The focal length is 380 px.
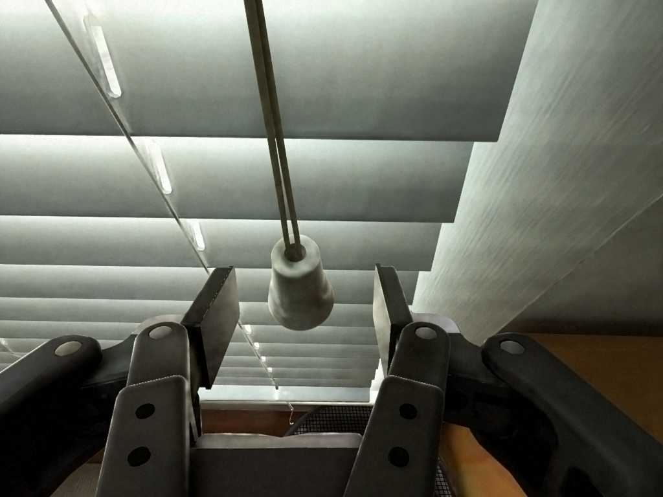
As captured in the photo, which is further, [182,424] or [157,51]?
[157,51]

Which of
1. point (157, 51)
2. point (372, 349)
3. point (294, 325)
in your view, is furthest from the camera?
point (372, 349)

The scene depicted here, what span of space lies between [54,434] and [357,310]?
0.597ft

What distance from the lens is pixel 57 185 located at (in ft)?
0.47

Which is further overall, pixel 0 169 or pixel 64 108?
pixel 0 169

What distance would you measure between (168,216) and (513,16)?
133mm

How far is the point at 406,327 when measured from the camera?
3.66 inches

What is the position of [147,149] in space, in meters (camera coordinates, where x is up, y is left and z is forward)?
(0.036, 0.066, 0.134)

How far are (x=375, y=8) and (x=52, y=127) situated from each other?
10.0 cm

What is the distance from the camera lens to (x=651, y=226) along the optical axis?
0.960 feet

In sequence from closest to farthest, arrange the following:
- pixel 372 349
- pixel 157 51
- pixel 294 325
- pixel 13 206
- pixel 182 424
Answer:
1. pixel 182 424
2. pixel 157 51
3. pixel 294 325
4. pixel 13 206
5. pixel 372 349

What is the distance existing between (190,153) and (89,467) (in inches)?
50.63

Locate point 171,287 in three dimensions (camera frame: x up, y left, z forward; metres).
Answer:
(-0.023, 0.094, 0.219)

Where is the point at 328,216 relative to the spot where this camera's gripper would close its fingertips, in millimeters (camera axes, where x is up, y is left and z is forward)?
(27, -8, 10)

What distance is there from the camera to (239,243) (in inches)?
7.05

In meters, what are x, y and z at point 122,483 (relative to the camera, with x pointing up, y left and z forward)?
(-0.033, 0.029, 0.052)

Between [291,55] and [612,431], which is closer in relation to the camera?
[612,431]

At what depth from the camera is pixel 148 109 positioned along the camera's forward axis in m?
0.11

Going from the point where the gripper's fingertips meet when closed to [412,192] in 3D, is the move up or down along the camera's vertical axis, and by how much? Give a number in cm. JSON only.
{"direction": "up", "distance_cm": 3.6}

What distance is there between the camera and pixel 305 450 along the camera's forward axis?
0.06 metres

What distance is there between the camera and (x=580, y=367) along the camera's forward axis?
1.426 feet

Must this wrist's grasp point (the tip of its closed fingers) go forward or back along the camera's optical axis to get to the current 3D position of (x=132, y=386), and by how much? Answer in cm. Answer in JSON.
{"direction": "back", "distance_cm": 7.0}

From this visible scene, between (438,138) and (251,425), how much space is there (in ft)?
3.87

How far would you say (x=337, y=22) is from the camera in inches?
3.79

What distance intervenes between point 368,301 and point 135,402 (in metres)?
0.17

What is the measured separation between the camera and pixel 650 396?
41.9 centimetres

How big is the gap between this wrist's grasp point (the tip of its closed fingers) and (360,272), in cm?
7.5
